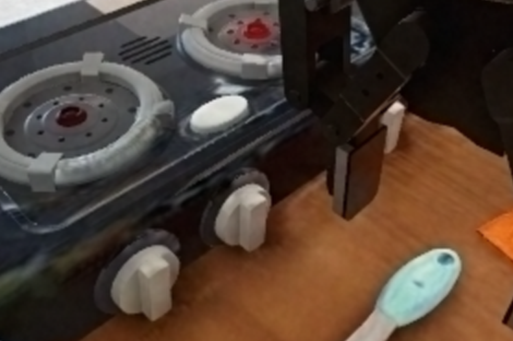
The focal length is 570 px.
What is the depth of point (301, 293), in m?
0.235
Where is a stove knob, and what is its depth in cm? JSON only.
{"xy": [237, 214], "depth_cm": 23.6}
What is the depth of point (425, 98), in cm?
16.6
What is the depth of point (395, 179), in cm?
28.7
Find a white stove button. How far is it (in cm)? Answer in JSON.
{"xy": [218, 109], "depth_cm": 25.7}
